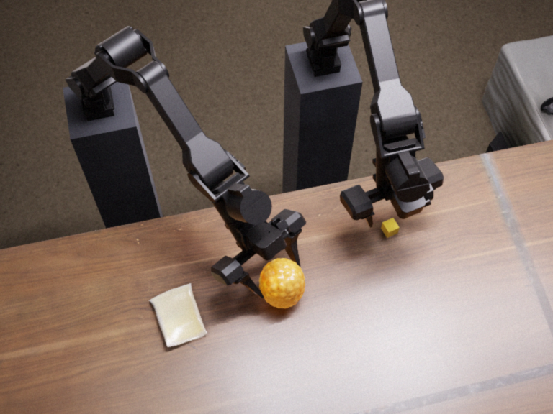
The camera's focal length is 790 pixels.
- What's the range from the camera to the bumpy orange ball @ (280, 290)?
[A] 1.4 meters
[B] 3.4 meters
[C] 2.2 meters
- [A] 1.4 meters
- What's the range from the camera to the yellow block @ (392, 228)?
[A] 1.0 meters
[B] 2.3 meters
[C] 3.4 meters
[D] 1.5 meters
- [D] 1.5 meters
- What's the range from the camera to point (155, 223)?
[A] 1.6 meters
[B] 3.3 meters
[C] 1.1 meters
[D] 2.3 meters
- [A] 1.6 meters
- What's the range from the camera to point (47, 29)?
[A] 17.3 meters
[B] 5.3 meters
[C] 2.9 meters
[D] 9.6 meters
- [C] 2.9 meters
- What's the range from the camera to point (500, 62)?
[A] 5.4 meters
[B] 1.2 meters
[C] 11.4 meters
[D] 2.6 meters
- [D] 2.6 meters
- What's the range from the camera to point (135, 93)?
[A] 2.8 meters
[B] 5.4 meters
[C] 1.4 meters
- [A] 2.8 meters
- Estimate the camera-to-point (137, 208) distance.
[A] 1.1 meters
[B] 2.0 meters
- [B] 2.0 meters
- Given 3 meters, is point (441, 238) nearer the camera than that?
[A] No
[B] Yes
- [B] Yes
